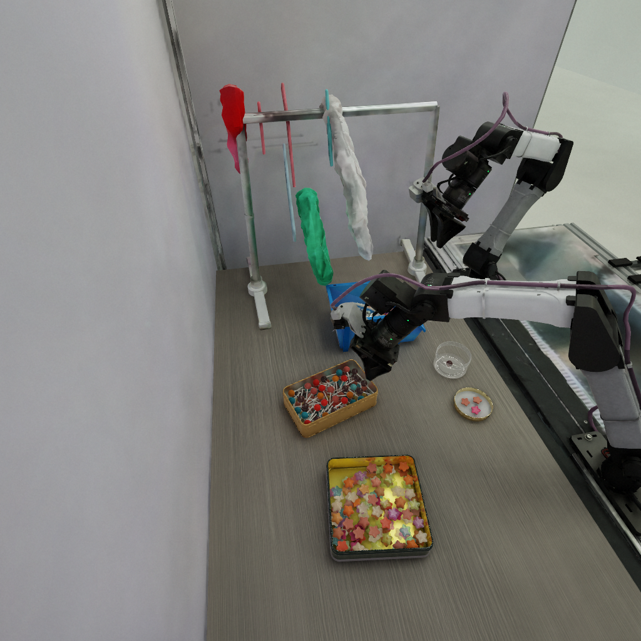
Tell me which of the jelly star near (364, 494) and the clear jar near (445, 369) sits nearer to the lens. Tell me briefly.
The jelly star is in front.
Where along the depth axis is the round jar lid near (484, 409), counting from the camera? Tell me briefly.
It's roughly 91.0 centimetres from the lens.
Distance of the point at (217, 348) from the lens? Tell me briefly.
That's 105.7 centimetres.
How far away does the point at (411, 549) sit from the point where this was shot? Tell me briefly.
Roughly 66.5 centimetres from the viewpoint.
